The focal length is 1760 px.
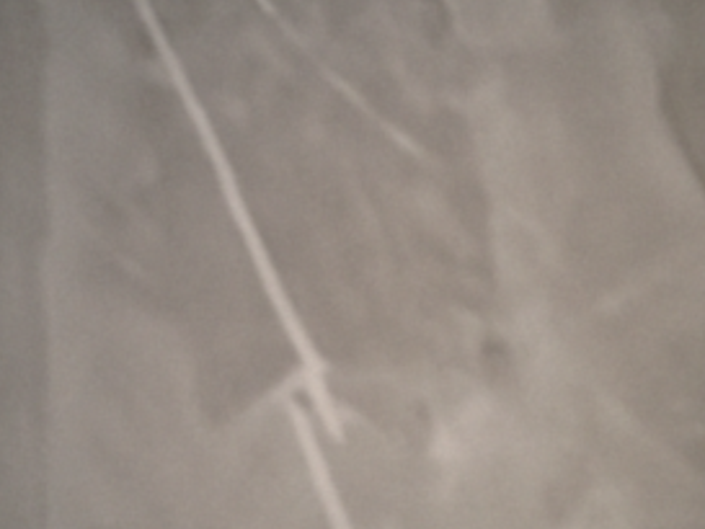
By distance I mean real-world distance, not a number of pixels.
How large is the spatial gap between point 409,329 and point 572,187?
2.5 cm

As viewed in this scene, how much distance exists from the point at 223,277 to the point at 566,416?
0.043 m

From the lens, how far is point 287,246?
0.205m

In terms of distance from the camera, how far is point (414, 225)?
0.205m

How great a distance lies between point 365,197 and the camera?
205 millimetres

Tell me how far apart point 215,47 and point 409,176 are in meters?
0.027

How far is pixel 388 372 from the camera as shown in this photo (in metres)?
0.202

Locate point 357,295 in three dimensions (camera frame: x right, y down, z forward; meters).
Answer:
(0.001, 0.004, 0.204)

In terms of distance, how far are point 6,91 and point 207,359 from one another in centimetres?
3.9

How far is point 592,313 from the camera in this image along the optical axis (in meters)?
0.203

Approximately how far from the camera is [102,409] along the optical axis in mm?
202

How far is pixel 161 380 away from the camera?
20.3 centimetres

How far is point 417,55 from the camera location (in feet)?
0.681

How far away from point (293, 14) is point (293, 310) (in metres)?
0.035

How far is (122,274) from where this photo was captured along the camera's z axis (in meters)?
0.205

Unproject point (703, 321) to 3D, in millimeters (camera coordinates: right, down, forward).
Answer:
(41, 7, 203)

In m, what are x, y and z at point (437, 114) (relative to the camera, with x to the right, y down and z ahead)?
(0.010, -0.017, 0.207)
